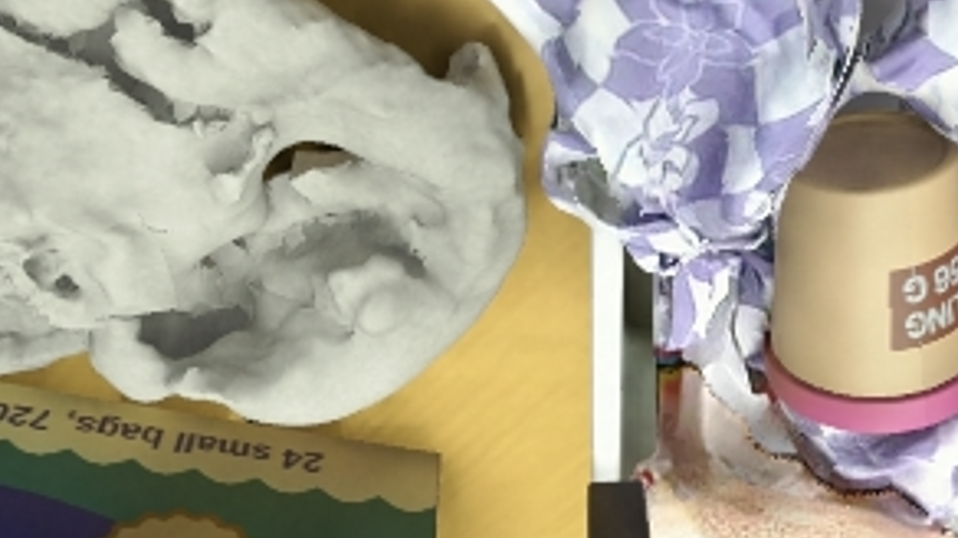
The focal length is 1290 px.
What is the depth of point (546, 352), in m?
0.490
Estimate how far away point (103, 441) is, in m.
0.487
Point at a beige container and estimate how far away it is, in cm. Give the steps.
Location: (903, 290)
Edge pixels: (875, 108), (875, 396)
Size in pixels = 396 − 108 = 288 px
Actual size ≈ 6.3 cm
Depth = focal length × actual size ÷ size in pixels = 1290 × 6.3 ÷ 288 = 28.2 cm
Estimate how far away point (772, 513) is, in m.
0.305
